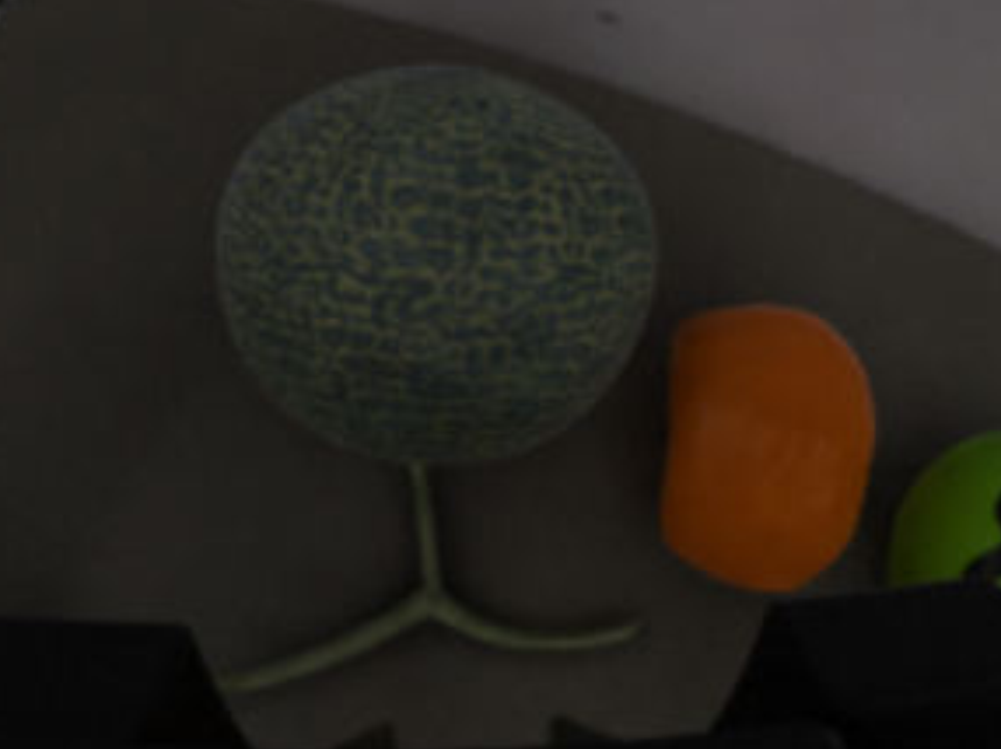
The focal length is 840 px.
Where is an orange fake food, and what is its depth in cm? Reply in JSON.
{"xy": [764, 523], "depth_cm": 22.0}
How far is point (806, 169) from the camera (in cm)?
32.0
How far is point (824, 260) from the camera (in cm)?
30.8
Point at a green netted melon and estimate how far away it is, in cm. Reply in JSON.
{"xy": [491, 250], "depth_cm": 18.1}
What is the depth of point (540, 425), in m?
0.213
